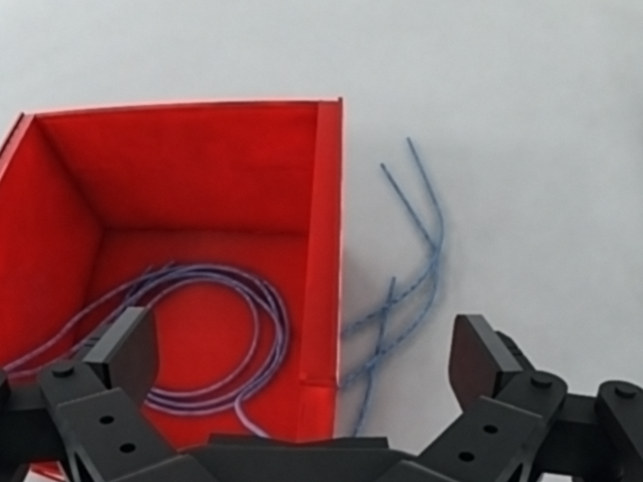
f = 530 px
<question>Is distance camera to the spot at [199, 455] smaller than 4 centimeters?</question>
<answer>No</answer>
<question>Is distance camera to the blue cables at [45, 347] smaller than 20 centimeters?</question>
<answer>No</answer>
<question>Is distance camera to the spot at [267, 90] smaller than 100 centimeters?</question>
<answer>Yes</answer>
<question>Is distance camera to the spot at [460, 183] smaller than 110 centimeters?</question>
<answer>Yes</answer>
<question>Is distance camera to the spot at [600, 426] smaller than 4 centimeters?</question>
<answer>No</answer>
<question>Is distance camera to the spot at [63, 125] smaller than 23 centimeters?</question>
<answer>No</answer>
